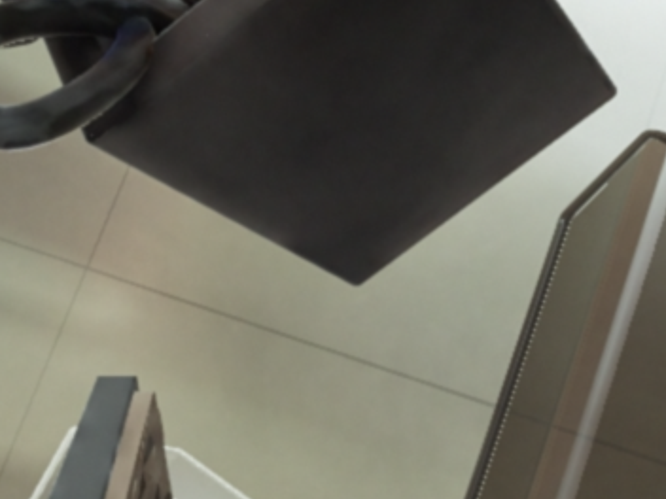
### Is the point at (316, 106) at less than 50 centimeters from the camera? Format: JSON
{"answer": true}

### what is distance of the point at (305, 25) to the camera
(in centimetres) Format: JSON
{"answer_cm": 19.3}

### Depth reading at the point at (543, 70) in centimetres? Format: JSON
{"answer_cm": 23.6}

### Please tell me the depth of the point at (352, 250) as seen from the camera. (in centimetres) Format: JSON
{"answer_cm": 26.1}

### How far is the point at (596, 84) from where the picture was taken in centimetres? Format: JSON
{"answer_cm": 24.9}

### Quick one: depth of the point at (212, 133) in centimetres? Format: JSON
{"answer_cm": 20.6}

